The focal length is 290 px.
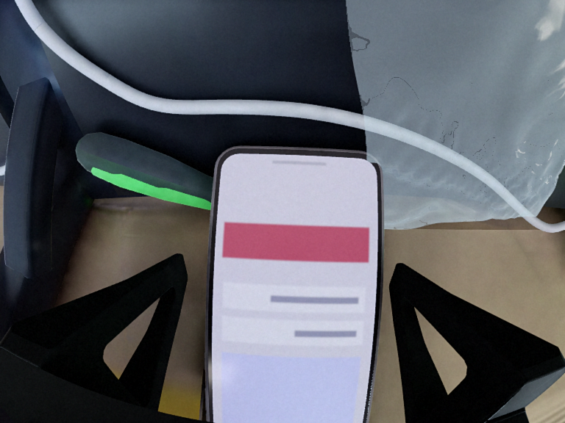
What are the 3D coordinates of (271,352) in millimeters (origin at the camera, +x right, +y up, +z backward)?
(-4, -59, -109)

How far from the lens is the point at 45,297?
0.397 feet

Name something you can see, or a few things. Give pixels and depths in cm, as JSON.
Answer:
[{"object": "white cable", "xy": [71, 56], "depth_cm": 8.0}, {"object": "phone", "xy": [275, 360], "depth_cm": 10.9}]

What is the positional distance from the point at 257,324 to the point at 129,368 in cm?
5.5

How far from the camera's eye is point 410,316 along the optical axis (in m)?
0.10

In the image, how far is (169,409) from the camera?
10.6 cm

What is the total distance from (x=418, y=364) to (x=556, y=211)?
0.795 ft

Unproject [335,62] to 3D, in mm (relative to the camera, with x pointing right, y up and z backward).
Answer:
(19, 55, -94)

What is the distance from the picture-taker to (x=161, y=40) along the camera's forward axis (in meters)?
0.09

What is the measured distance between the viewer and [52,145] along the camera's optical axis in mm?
111

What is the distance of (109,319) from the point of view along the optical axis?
62 millimetres

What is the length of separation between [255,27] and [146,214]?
13.3 cm

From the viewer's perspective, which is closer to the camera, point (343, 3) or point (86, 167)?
point (343, 3)

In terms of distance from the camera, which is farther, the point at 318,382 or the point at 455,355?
the point at 455,355

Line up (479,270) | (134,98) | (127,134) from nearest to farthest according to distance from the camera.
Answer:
1. (134,98)
2. (127,134)
3. (479,270)

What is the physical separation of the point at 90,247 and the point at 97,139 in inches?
3.31

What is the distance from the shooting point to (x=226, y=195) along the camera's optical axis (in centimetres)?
12.0

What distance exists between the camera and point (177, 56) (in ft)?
0.30
